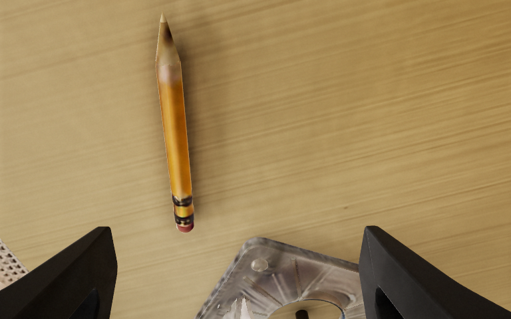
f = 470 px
how far left-right is the yellow pencil relative to the hand
In centimetres, please. Return JSON. Count right as positive.
=> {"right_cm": -1.9}
In which direction and by how much should the end effector translate sideways to align with the surface at (237,155), in centimetres? Return JSON. Count right as positive.
=> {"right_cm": -0.1}
if the hand moves 2cm straight ahead, does it still fall short of the yellow pencil
Return JSON.
=> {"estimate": true}
In a straight line, how far is the surface at (342,143) from the fingertips, in centimetres? Return JSON.
=> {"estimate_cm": 6.5}
fingertips to the surface at (110,157), forward component along the gripper's pointing direction only, in centimetres? Return JSON.
=> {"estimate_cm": 4.8}
What's the left-right separation from the fingertips to the surface at (110,157), in centimetres? Return JSON. Use signs: + is right.
=> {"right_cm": -4.4}
How far in front of the end effector tip, along its axis, is the surface at (237,155), in centimetres? Return JSON.
=> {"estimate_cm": 5.1}
